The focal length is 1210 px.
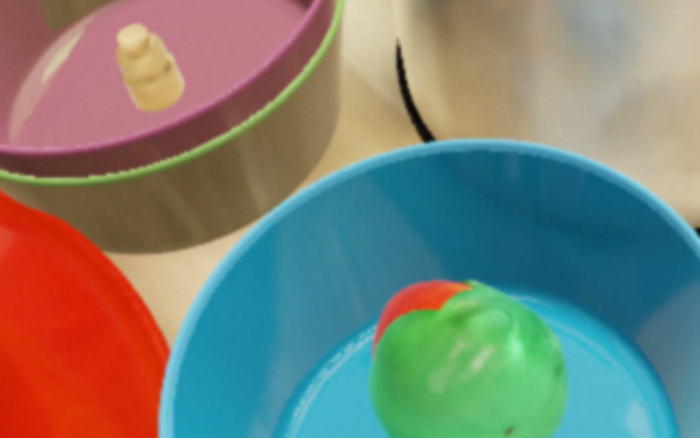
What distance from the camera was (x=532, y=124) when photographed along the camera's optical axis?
29.1 cm

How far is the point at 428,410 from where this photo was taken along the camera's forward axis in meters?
0.25

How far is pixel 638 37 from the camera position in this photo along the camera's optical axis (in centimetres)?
25.6

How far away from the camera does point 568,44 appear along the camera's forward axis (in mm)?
264

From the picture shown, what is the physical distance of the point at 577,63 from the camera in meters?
0.27

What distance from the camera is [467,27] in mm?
281

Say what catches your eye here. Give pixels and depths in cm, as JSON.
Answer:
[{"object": "green toy", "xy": [469, 356], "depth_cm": 24.7}]

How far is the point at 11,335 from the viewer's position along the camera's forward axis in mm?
314

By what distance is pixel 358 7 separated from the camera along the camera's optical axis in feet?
1.26

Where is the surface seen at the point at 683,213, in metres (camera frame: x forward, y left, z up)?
(0.299, -0.084, 0.001)
